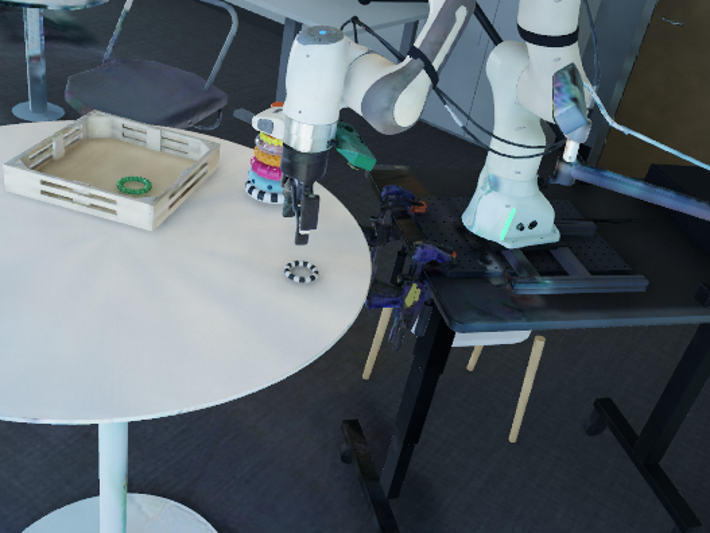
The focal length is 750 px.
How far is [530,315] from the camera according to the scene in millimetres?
1452

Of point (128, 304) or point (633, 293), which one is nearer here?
point (128, 304)

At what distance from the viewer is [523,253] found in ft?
5.321

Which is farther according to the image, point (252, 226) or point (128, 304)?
point (252, 226)

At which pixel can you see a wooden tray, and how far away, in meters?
(104,157), 1.556 meters

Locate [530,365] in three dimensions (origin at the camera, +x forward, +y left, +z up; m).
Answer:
(2.425, -0.574, -0.322)

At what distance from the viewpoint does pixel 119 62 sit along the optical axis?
287.6 cm

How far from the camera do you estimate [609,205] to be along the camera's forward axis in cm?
193.5

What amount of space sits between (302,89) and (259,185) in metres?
0.400

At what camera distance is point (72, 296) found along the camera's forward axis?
3.876 ft

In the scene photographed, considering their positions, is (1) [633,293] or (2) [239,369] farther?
(1) [633,293]

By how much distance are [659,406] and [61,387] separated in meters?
1.862

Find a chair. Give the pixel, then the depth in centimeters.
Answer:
(146, 92), 268.8 centimeters

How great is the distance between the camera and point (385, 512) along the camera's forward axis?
205.2cm

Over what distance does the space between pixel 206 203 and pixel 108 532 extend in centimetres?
82.3

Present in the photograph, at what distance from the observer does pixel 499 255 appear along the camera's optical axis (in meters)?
1.593

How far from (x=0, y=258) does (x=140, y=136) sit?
0.478 metres

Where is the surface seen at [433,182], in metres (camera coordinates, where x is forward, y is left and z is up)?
(1.853, -0.195, 0.208)

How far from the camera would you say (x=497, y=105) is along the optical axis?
1494 mm
